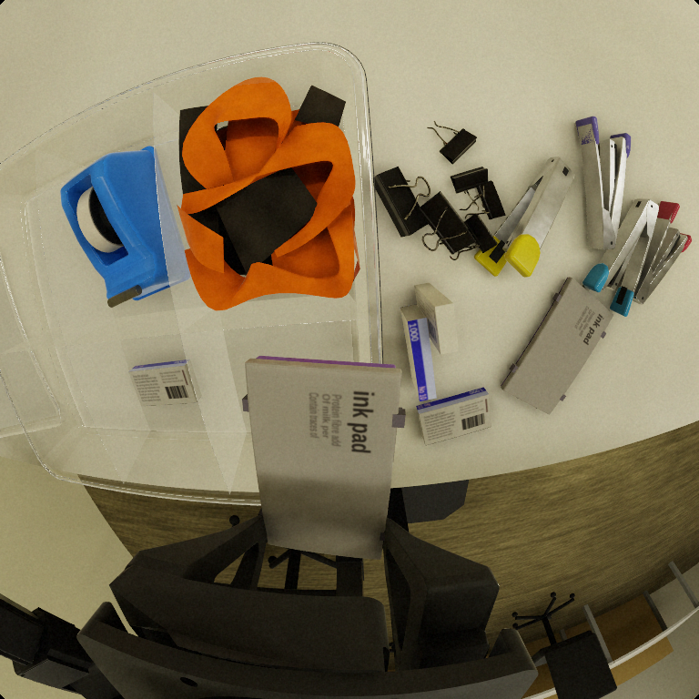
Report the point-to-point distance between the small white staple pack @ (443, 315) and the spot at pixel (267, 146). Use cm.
Close to 12.2 cm.
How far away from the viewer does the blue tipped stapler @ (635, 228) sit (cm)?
The depth is 17.0 cm.
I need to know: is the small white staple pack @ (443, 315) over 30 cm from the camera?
no
